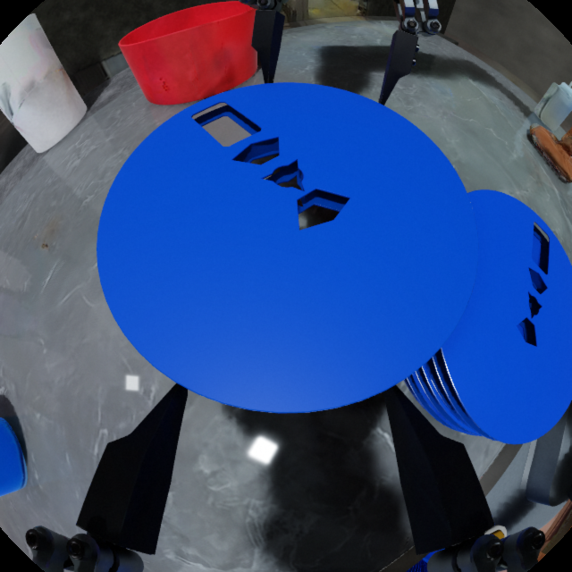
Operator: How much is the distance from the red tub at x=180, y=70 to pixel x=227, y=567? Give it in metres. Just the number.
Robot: 0.485
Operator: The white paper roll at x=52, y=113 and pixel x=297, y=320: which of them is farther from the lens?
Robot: white paper roll at x=52, y=113
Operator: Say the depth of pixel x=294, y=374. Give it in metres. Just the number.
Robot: 0.075
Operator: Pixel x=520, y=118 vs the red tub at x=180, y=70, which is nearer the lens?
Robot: red tub at x=180, y=70
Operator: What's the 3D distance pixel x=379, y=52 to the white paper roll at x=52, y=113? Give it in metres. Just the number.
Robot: 0.572
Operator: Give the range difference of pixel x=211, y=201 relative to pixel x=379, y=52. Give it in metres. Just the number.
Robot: -0.224
